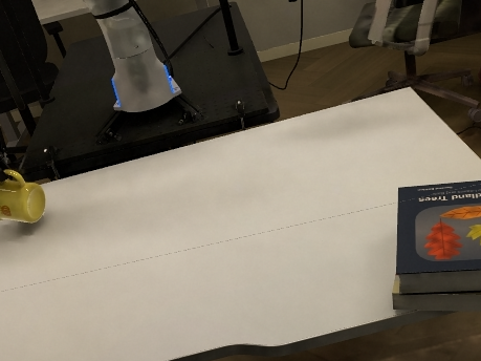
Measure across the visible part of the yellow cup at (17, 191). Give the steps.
Real size ≈ 10.1 cm
Opposite edges: (15, 220), (19, 174)
Size in pixels = √((19 − 15)² + (220 − 174)²) = 46 px
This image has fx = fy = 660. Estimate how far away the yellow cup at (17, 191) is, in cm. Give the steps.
Depth = focal length × real size ÷ size in pixels = 660 × 10.1 ÷ 46 = 144.9 cm
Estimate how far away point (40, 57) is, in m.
3.085
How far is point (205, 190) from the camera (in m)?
1.432
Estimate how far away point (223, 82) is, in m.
1.863
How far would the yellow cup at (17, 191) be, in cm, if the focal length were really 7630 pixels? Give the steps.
Depth = focal length × real size ÷ size in pixels = 7630 × 10.1 ÷ 46 = 1675.3 cm
